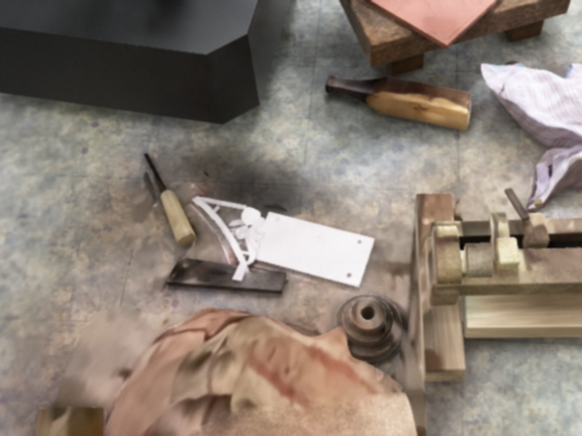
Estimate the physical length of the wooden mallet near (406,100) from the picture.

Roughly 31 cm

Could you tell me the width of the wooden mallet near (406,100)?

Roughly 8 cm

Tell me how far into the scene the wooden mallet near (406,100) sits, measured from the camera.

Roughly 165 cm

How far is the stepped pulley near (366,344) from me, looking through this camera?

Roughly 140 cm

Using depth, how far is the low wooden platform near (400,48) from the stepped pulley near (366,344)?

Roughly 63 cm

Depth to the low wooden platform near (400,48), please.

Roughly 166 cm

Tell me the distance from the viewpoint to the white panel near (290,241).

Roughly 154 cm

